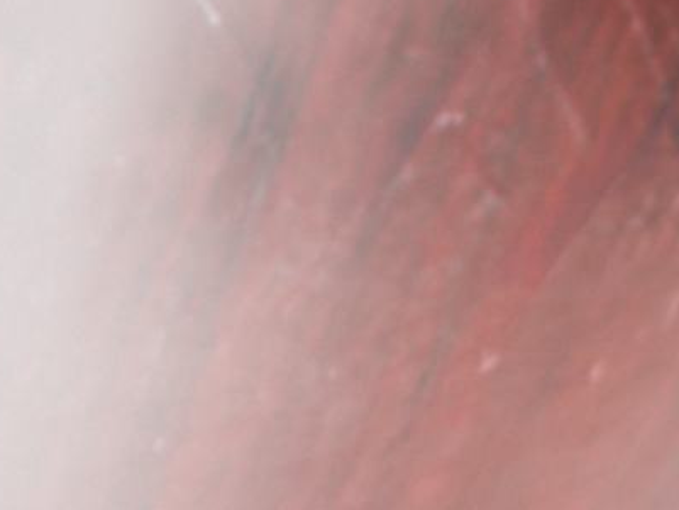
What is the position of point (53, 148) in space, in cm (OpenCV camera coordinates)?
(-4.2, -1.6, 22.0)

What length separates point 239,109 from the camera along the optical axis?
21.8cm

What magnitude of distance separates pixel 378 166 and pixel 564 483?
58mm

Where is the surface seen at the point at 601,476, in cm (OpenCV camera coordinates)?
(4.1, 3.4, 23.1)

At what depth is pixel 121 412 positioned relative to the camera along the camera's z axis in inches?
9.04

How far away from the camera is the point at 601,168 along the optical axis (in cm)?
21.9

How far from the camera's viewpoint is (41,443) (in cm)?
23.1

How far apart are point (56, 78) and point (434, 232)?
0.059 metres

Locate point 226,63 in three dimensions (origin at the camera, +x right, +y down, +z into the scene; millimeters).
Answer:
(-16, -28, 216)

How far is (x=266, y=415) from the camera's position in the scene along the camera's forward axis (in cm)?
22.9

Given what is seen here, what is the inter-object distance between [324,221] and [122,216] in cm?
3.0

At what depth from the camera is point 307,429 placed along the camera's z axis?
230 mm

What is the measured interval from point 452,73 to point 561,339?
44 mm

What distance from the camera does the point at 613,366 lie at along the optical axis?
22.7 cm

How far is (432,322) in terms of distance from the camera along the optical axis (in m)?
0.225

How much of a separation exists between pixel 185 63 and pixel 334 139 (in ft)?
0.079

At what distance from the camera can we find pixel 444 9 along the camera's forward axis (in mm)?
214

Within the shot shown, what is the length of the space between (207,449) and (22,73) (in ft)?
0.207
